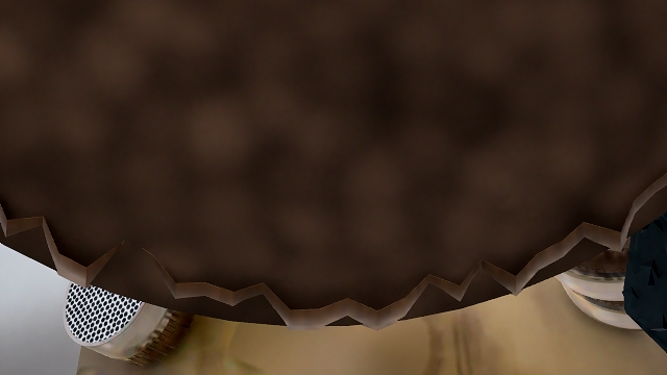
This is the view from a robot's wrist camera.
Estimate depth: point (x=598, y=200). Answer in mm.
Answer:
51 millimeters
Point (x=363, y=216) is how far from the camera, in mm?
Answer:
49 millimeters
How far back from the lens is point (x=627, y=59), in mm?
Answer:
49 millimeters
Along the viewing direction, how far away is point (x=226, y=247), in mm?
Answer:
49 millimeters
For this photo, is point (x=467, y=324) or point (x=187, y=10) closer to the camera?
Answer:
Point (x=187, y=10)
What's the distance from my viewpoint to point (x=484, y=89), in mm?
Answer:
48 millimeters
